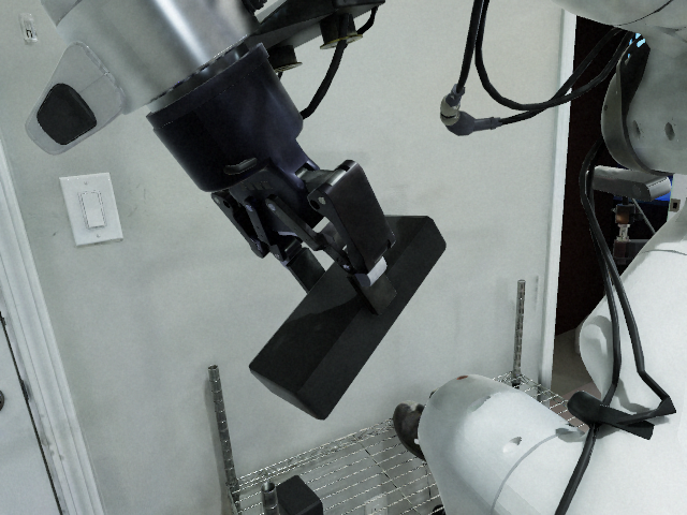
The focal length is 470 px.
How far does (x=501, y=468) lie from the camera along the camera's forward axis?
32.2cm

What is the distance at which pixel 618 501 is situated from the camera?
267mm

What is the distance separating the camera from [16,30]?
29.01 inches

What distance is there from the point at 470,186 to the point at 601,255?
3.072 feet

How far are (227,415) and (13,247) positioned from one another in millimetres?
556

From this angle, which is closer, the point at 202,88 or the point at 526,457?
the point at 202,88

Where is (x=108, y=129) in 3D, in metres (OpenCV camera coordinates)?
(-0.416, -0.228, 0.828)

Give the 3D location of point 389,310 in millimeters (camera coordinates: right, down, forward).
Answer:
(31, 36, 317)

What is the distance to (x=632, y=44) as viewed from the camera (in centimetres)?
37.6

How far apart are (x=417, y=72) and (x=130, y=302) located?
0.813 metres

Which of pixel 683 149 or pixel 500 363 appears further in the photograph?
pixel 500 363

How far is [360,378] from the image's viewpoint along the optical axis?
123.4 cm

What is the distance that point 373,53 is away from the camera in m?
1.038

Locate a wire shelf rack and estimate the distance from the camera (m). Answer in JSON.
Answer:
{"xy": [217, 392], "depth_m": 0.992}

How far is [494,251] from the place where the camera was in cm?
136.2

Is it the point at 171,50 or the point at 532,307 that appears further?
the point at 532,307

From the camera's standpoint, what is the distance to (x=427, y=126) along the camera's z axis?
1.152 m

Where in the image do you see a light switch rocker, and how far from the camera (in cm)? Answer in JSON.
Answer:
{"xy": [94, 210], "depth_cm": 83.7}

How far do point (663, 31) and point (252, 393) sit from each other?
3.303ft
